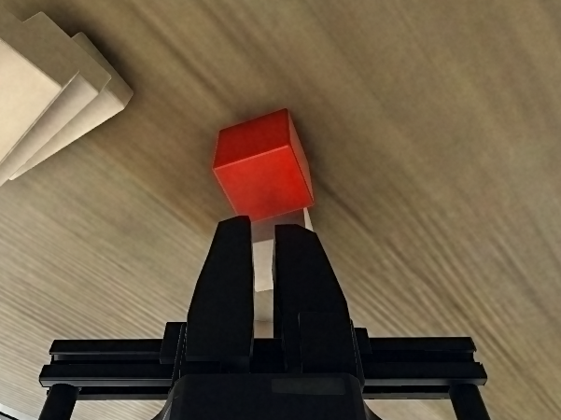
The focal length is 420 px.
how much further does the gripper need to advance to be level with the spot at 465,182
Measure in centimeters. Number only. 4.9
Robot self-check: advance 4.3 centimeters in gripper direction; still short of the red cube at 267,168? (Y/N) N
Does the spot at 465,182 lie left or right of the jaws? right
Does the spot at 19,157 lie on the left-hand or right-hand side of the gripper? left
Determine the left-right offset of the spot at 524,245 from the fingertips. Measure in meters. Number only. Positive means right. 0.127
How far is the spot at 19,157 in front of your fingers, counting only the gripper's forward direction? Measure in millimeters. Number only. 23
